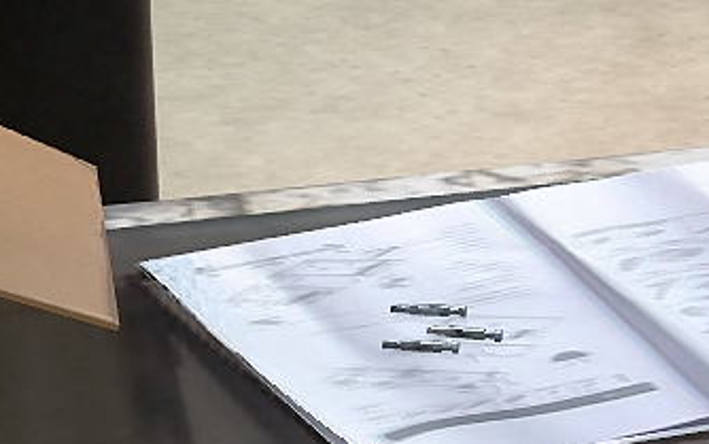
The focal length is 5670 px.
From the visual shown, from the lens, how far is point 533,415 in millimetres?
2738

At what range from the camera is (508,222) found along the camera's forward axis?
2.951 m

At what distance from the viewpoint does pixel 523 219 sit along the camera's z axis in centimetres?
295.4

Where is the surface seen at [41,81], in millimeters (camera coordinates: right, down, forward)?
(-169, -76, 3067)

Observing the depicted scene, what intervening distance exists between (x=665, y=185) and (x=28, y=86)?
0.353 metres

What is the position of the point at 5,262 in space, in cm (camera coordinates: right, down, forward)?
(-16.5, 1.9, 267.8)

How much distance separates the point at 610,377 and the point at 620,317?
0.070m

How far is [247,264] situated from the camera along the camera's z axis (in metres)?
2.910

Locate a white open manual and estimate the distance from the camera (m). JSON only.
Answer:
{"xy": [625, 334], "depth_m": 2.819}

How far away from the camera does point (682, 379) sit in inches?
109.08

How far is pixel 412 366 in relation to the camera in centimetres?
279.2

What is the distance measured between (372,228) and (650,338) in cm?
19.9

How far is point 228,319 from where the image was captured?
2.847 metres

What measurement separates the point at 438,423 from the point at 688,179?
1.054 feet

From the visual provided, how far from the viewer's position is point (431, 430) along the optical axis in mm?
2725
